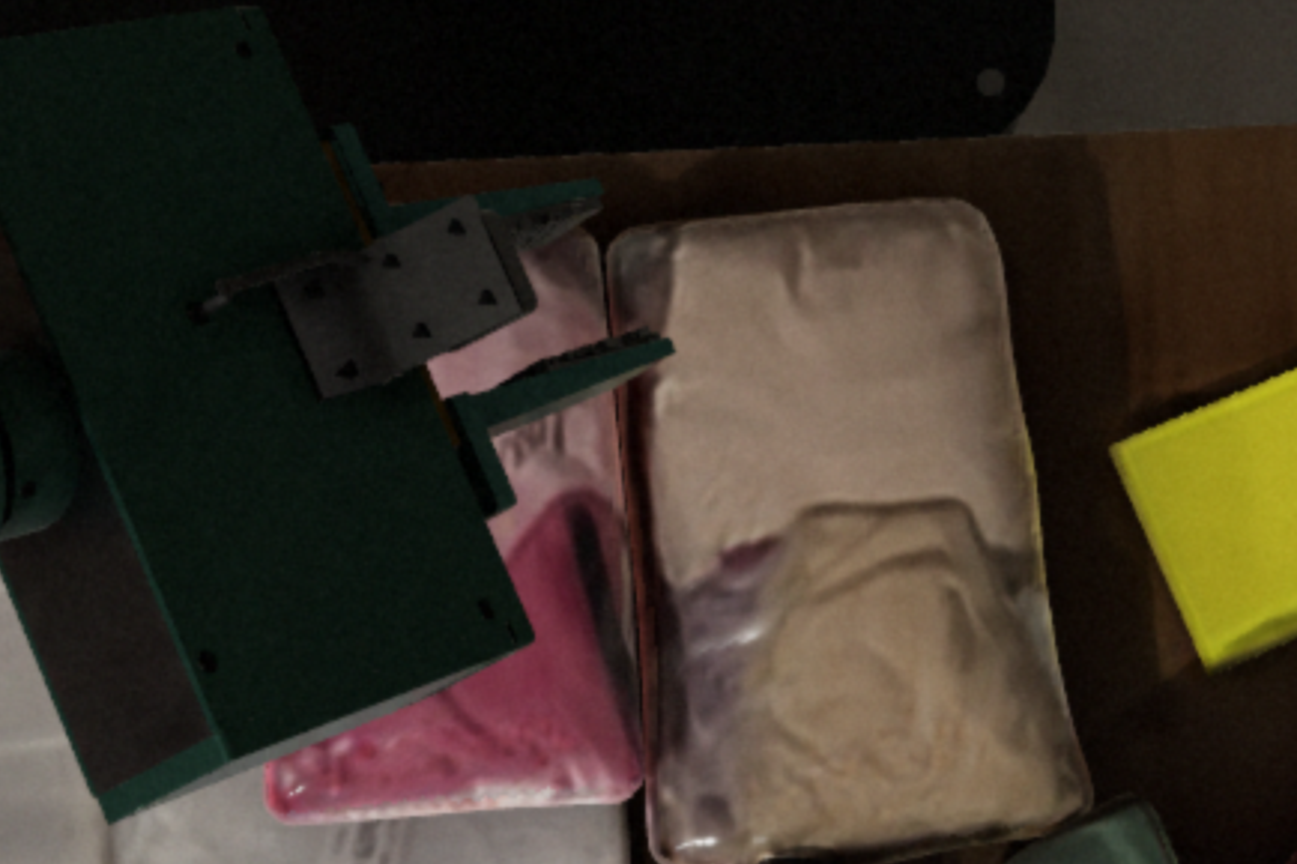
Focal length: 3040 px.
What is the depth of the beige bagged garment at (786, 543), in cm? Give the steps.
True size ≈ 12.1 cm
Endpoints: (634, 558), (1039, 520)
Size in the image = √((1039 − 634)² + (558 − 520)²) = 407 px
Depth = focal length × true size / size in the image = 3040 × 12.1 / 407 = 90.4 cm
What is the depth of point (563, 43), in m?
1.33
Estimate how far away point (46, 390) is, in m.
0.58
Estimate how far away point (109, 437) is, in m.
0.58
